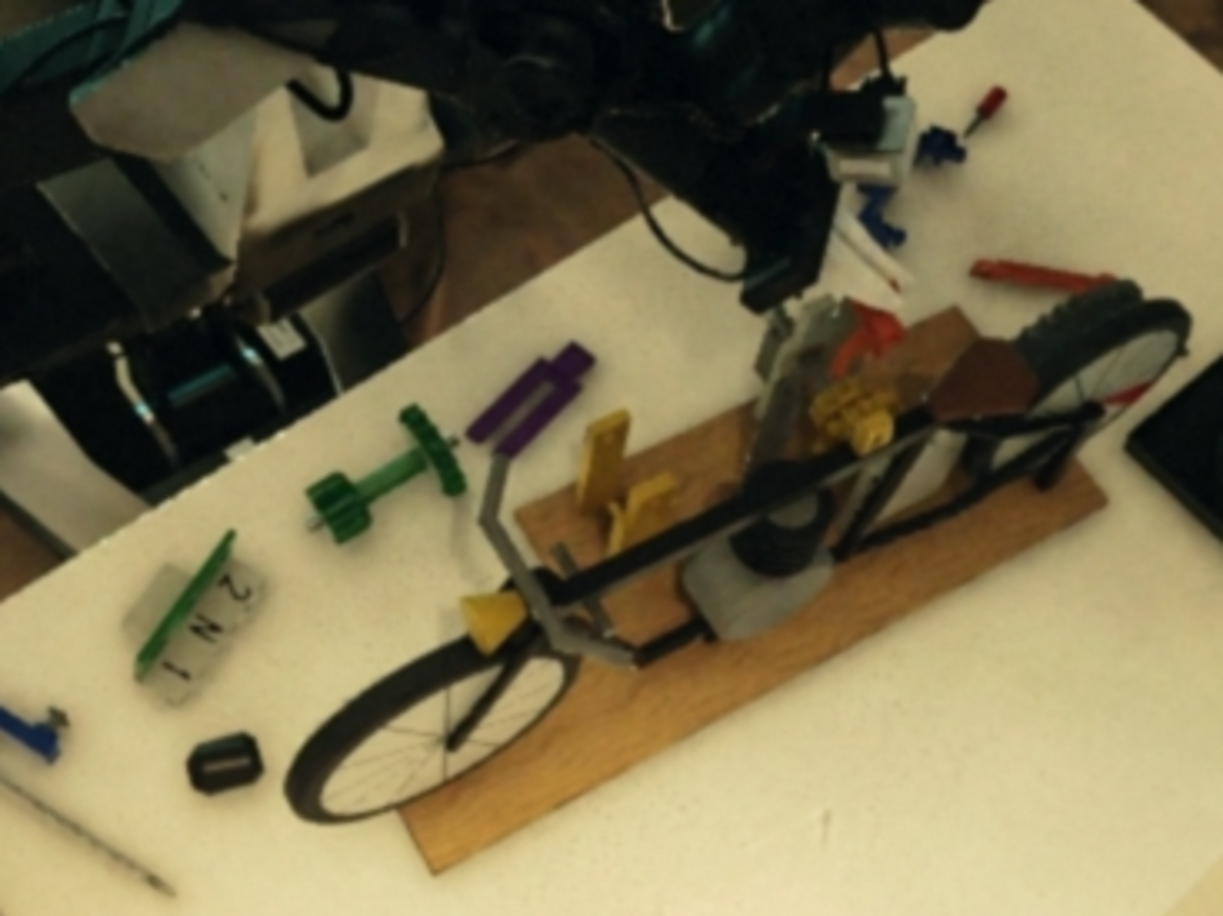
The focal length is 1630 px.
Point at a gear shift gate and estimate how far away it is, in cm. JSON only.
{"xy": [178, 634], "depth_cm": 97.8}
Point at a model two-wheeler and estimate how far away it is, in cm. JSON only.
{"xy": [604, 677], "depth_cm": 101.0}
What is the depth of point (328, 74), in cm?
116.6
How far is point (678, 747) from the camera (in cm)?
100.9
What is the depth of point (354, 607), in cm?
101.9
